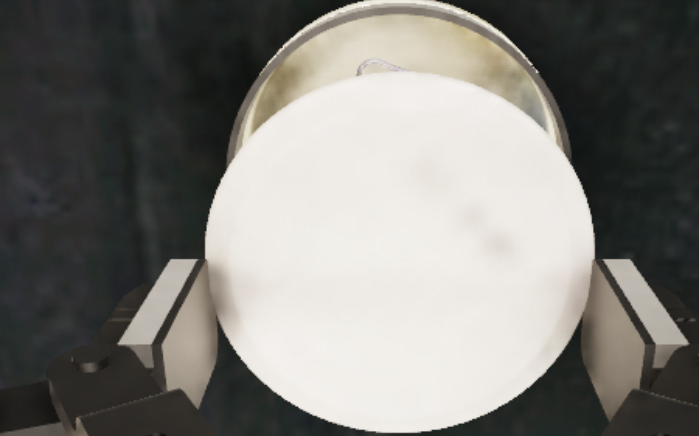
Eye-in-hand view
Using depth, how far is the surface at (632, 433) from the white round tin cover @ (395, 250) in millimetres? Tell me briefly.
About 69 millimeters, straight-line.
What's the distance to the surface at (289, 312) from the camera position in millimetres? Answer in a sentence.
Its depth is about 157 millimeters.
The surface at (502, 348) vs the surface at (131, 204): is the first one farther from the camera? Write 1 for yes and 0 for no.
0
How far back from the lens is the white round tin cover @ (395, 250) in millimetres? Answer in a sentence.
The depth is 151 millimeters.
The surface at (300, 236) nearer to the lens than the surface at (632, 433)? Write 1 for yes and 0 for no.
0
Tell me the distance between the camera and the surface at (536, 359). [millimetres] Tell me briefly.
Close to 158 millimeters.
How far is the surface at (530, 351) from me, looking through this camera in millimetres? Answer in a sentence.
It's roughly 158 millimeters from the lens.
